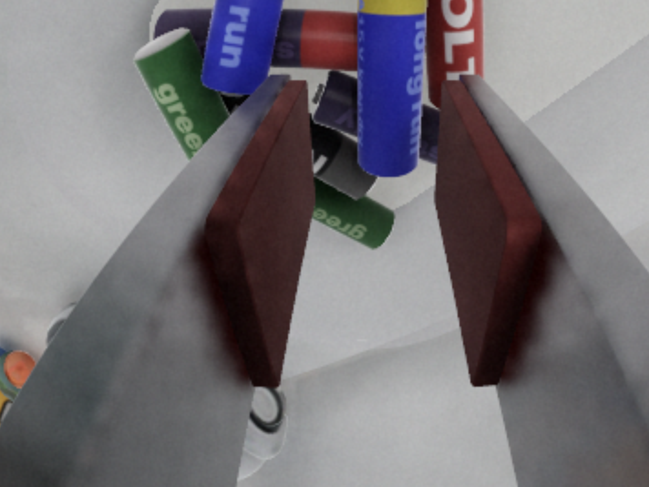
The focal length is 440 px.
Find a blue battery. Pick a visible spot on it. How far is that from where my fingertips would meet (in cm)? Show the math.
Where the fingertips would meet: at (374, 142), depth ~ 7.6 cm
Blue battery: at (387, 95), depth ~ 8.7 cm
Forward = object depth - fingertip depth = 8.7 - 7.6 = 1.1 cm
Right of the fingertips ~ 0.2 cm
Down from the fingertips ~ -1.1 cm
Total distance = sqrt(forward**2 + right**2 + down**2) = sqrt(1.1**2 + 0.2**2 + (-1.1)**2) = 1.6 cm
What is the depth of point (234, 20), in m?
0.075
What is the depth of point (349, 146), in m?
0.114
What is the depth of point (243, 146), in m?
0.046
